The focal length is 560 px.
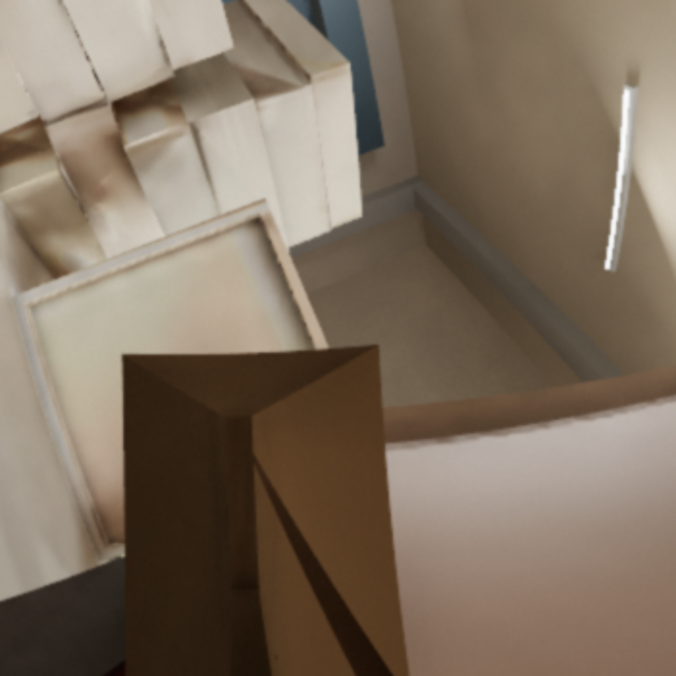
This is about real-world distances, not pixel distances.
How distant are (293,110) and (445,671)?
48.2cm

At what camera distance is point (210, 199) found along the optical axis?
491mm

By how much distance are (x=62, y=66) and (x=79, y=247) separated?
0.173 m

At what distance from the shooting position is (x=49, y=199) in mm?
409

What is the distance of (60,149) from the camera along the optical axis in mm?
400

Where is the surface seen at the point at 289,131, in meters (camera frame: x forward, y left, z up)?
(0.469, 0.041, 0.181)

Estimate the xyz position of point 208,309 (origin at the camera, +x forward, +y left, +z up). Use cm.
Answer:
(38.6, 9.0, 1.9)

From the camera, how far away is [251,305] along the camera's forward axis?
38.9 cm

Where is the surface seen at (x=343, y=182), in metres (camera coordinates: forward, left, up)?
(0.550, -0.007, 0.156)

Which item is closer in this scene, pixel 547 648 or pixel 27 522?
pixel 547 648

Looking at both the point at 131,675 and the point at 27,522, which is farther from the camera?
the point at 27,522

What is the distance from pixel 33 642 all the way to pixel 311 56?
0.478 metres

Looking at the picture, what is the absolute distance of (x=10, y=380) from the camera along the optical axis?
31.6 cm

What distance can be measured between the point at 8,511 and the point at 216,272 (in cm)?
21.5

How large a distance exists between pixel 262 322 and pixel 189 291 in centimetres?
5.7

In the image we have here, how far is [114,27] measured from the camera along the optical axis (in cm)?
34.5

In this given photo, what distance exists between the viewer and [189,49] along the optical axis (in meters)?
0.386

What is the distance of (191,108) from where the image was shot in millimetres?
421

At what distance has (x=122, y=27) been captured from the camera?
1.143 ft

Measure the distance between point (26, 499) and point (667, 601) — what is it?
0.334 m
